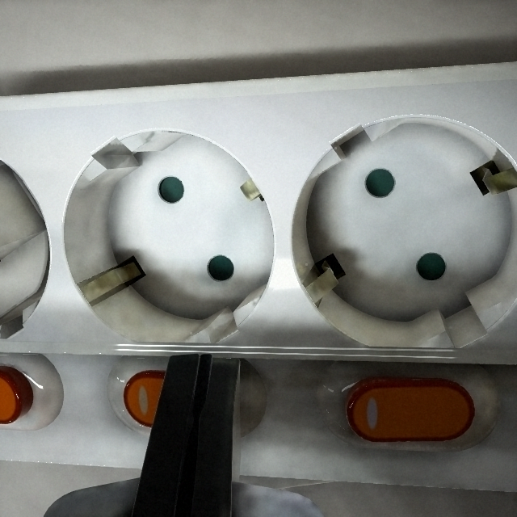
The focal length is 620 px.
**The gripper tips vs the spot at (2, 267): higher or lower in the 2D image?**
lower

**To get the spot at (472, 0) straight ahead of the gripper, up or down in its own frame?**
up

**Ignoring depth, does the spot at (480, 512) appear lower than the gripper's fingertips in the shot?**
yes

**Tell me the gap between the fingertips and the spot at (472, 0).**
around 9.9 cm

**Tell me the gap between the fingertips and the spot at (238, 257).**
around 3.3 cm

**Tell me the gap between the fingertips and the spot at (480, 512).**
around 8.5 cm

